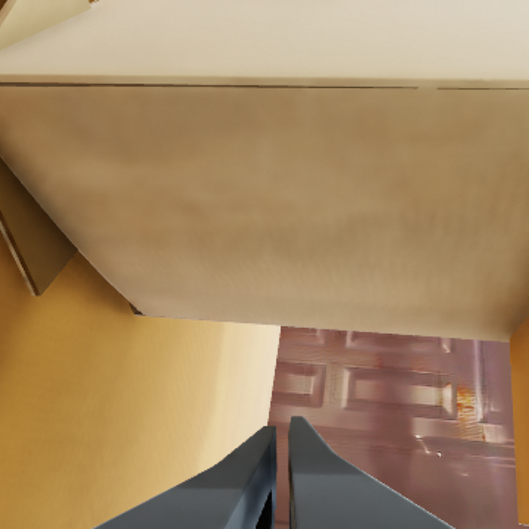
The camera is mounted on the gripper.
Depth estimate for pixel (x=254, y=279), please. In cm, please.
Answer: 15.1
How far would the fingers have to move in a straight line to touch the brown cardboard box @ (x=253, y=203), in cm?
Answer: 5.6
How far sideways must you move the gripper to be aligned with pixel (x=254, y=279), in cm? Use signs: + is right.
Answer: -1.0
In the wrist camera's image, what's the vertical gap between pixel (x=254, y=279) and the gripper's pointing direction, in cm? Count up as positive.
Answer: +2.7
